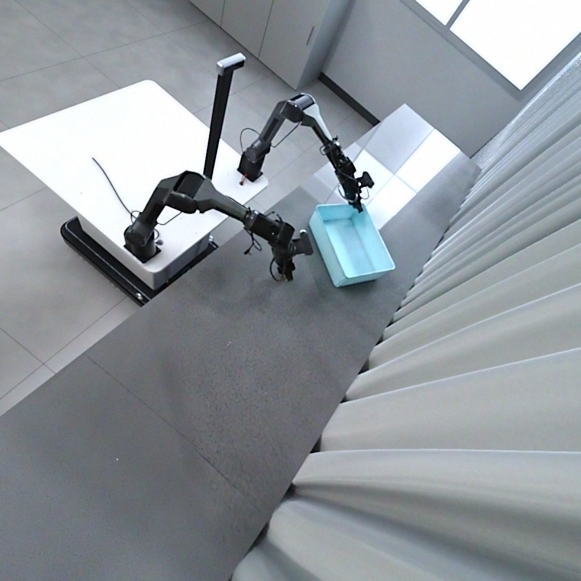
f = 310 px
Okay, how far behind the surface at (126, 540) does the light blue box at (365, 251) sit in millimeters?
627 mm.

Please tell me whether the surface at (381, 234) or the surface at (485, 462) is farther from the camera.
The surface at (381, 234).

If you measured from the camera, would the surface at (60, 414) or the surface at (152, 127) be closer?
The surface at (60, 414).

